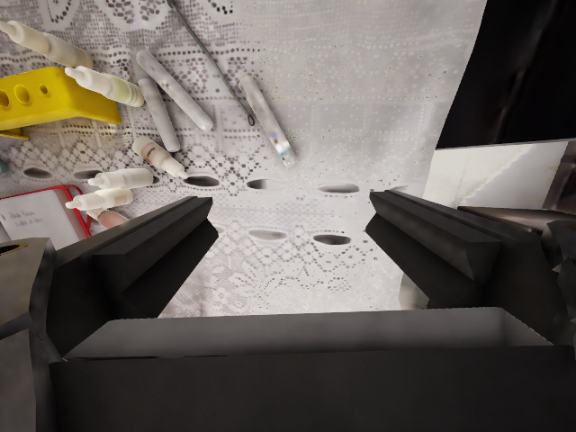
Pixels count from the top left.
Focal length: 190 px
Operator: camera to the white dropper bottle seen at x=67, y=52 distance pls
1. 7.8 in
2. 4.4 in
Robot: 1
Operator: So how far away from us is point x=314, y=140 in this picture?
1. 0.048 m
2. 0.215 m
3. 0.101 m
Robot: 2
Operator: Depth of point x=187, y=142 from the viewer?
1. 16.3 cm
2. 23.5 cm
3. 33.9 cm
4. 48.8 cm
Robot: 2
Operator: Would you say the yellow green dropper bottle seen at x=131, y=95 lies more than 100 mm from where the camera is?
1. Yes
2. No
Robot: 1
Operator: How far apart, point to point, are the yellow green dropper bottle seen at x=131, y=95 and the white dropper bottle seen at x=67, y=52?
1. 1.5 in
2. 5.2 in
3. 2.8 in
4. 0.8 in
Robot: 3
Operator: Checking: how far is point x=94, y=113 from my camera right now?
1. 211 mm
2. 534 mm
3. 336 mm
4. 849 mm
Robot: 1
